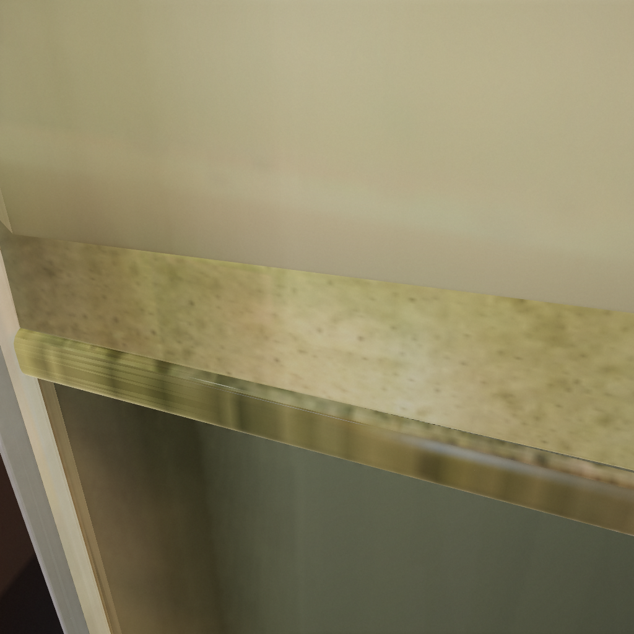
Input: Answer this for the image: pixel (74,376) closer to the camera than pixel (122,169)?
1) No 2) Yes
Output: 1
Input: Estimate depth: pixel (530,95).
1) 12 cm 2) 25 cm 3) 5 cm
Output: 2
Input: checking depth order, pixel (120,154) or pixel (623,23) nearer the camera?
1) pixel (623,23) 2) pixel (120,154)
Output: 1
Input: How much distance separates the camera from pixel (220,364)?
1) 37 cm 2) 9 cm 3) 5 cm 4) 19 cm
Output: 1
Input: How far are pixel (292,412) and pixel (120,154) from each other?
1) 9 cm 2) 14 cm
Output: 2
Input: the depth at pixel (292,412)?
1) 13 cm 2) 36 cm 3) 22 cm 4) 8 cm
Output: 2
